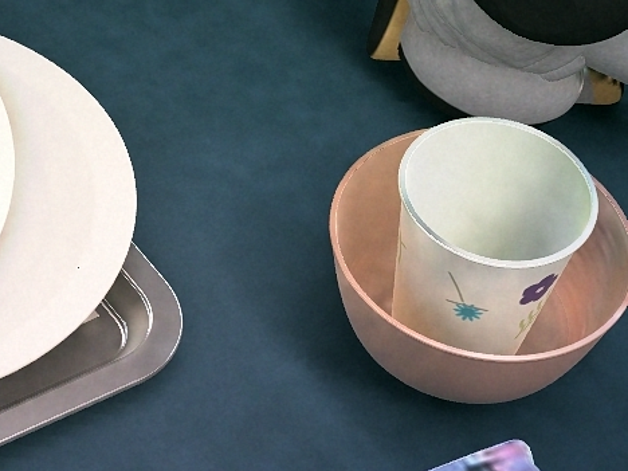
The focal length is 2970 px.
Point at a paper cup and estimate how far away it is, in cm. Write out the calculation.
Position in the image: (481, 240)
Edge pixels: (398, 191), (562, 273)
Apparent size = √((562 − 398)² + (273 − 191)²) = 183 px
Real size ≈ 6.9 cm
Depth = focal length × real size / apparent size = 2970 × 6.9 / 183 = 112.0 cm
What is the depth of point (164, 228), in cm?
119.5
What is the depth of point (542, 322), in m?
1.177
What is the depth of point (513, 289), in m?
1.105
